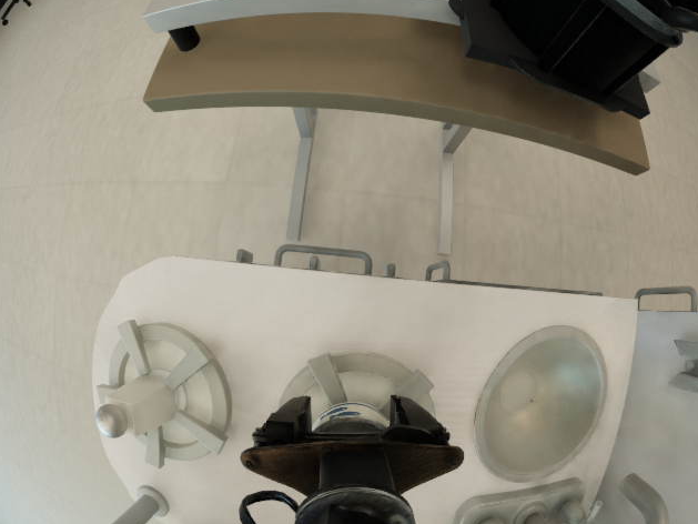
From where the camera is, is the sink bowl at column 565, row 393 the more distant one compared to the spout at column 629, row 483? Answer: yes
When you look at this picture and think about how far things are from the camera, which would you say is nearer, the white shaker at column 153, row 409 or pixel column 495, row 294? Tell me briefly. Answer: That's the white shaker at column 153, row 409.
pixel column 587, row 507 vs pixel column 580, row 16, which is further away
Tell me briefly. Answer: Pixel column 587, row 507 is the more distant one.
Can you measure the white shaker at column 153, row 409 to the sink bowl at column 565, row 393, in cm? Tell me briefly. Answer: I'd say 40.3 cm.
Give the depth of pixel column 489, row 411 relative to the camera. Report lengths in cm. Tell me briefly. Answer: About 28.6 cm.
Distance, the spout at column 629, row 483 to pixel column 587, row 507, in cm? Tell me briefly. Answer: That's roughly 18.0 cm.
